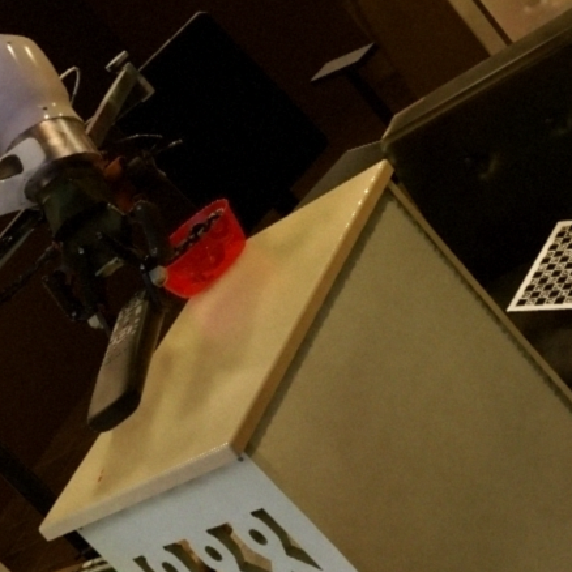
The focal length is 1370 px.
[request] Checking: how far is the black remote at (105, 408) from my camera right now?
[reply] 116.3 cm
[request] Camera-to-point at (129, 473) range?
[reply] 116.5 cm
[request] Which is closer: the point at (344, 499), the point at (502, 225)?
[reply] the point at (344, 499)
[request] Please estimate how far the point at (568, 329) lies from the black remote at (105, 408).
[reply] 153.2 cm
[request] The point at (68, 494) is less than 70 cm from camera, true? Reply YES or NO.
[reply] NO
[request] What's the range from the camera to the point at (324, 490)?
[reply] 112.4 cm
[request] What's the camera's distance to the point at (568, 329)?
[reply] 253.8 cm
